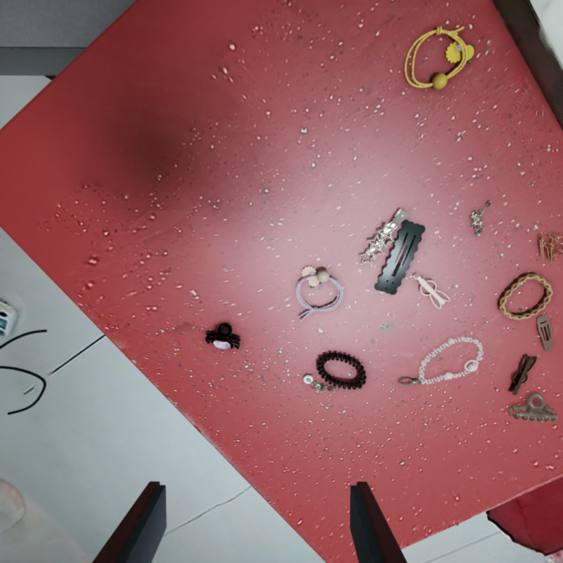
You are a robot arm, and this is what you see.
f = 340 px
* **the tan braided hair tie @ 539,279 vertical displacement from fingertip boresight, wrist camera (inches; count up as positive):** 3.3
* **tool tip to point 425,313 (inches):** 12.4
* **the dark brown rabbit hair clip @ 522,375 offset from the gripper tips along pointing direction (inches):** 10.6
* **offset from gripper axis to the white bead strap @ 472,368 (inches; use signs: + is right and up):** [9.8, -1.2]
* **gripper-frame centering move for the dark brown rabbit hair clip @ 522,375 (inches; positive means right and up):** [12.4, -1.6]
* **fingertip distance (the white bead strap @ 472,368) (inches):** 14.4
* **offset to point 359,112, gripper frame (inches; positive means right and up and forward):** [3.4, 9.9, 7.7]
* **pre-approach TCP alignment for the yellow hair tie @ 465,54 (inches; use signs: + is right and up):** [7.1, 11.7]
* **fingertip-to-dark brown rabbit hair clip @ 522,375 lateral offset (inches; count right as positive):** 12.4
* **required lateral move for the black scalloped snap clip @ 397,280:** right
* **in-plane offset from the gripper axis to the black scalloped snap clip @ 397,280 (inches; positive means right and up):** [5.6, 3.2]
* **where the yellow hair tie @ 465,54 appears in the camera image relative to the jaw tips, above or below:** above
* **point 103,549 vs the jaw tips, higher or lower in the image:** lower
